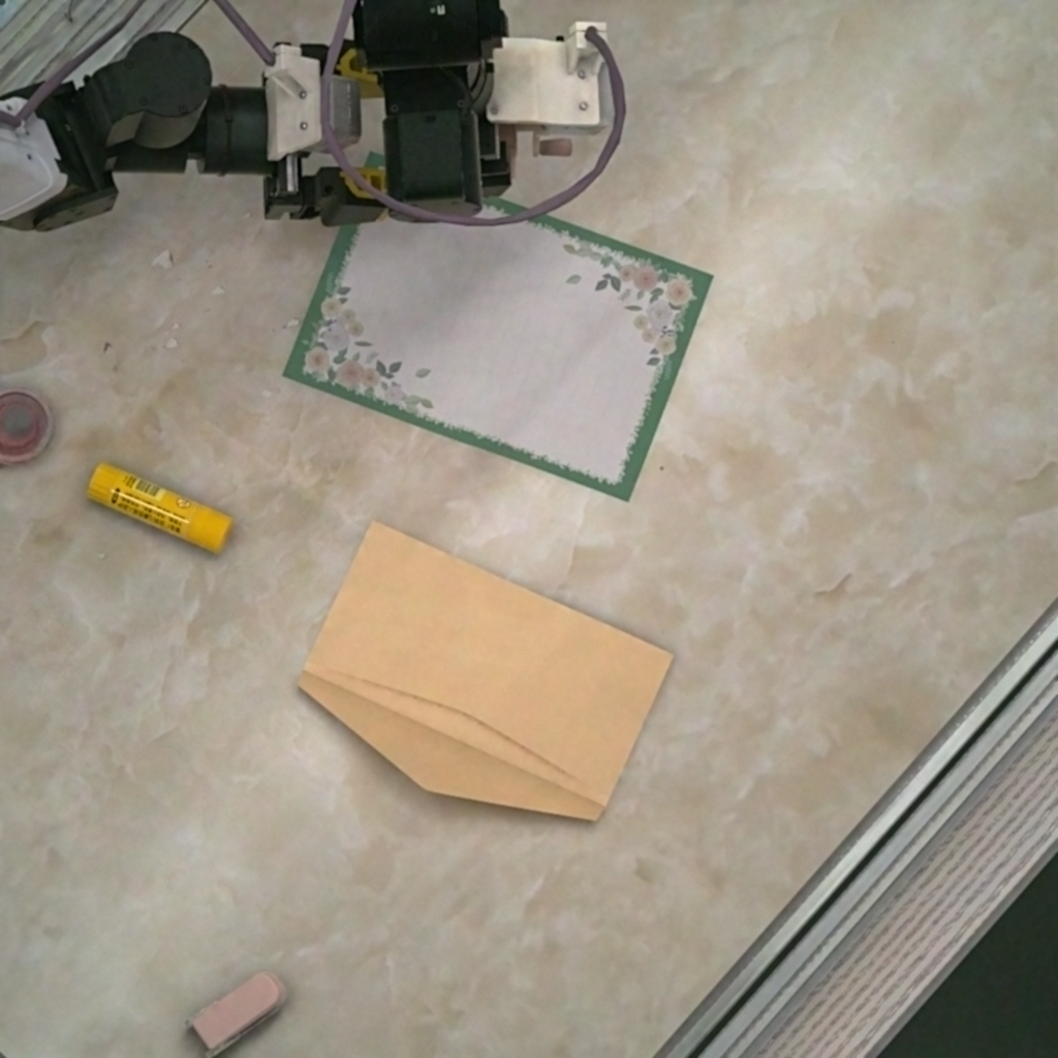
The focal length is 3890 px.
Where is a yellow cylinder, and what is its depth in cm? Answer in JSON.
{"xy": [215, 533], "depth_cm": 256.3}
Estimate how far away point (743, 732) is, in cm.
257.0
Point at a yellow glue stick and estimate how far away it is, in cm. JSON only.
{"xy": [178, 511], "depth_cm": 256.5}
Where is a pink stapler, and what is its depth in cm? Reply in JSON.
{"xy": [237, 1019], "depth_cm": 250.2}
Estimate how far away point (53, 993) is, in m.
2.540
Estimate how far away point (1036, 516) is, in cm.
259.4
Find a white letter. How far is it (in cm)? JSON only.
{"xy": [400, 334], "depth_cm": 261.0}
